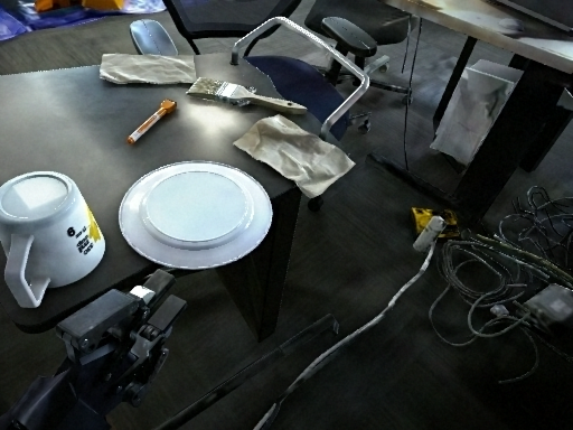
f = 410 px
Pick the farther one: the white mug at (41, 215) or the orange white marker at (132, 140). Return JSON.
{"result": "orange white marker"}

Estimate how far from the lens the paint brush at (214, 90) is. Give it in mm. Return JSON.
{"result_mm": 710}

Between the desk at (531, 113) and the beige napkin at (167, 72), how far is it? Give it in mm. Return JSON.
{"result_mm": 1124}

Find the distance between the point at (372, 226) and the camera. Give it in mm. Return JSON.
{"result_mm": 1529}

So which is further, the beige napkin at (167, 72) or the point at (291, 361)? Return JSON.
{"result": "point at (291, 361)"}

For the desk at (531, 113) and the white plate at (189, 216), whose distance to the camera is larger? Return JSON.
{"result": "desk"}

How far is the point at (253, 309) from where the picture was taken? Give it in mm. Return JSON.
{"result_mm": 1024}

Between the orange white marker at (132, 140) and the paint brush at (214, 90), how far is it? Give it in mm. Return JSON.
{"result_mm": 183}

